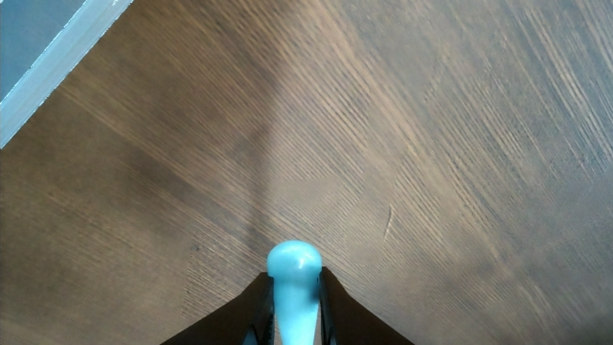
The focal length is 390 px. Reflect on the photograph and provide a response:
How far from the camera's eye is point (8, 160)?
0.735 ft

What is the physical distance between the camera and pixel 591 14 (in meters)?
0.203

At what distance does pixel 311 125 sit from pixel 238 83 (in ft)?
0.155

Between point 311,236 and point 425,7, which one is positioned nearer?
point 425,7

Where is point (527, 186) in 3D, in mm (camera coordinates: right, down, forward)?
(149, 9, 262)

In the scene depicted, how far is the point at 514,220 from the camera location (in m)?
0.279

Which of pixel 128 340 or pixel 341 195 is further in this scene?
pixel 128 340

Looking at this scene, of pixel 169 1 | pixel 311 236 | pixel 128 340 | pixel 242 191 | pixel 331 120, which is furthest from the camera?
pixel 128 340

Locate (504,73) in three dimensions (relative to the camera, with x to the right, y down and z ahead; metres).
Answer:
(0.110, -0.055, 0.217)

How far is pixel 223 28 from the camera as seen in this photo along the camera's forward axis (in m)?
0.193

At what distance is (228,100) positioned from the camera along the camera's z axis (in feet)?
0.702

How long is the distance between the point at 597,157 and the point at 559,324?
0.595 ft

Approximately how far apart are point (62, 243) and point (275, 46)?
194mm

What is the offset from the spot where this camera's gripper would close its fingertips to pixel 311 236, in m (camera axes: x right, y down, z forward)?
(0.008, -0.004, 0.109)

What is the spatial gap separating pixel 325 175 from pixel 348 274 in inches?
3.66

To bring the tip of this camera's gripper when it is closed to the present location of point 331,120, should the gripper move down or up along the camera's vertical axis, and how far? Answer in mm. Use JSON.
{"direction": "up", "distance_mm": 79}

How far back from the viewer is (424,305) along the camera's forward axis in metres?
0.323

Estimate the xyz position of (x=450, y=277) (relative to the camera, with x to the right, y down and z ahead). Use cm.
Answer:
(11.4, 8.3, 30.7)

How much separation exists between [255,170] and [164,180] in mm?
56

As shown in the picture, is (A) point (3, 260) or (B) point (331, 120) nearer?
(B) point (331, 120)

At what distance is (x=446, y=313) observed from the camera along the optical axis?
33.2 cm

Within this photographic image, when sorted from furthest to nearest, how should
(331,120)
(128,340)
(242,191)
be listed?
(128,340) → (242,191) → (331,120)

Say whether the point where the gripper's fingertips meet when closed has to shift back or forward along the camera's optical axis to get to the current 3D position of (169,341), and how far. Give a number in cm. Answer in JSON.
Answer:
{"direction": "back", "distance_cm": 7.1}

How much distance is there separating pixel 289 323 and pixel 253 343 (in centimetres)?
6.4

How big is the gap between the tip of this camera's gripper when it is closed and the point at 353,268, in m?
0.138

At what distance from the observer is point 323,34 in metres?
0.199

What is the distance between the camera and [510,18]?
201mm
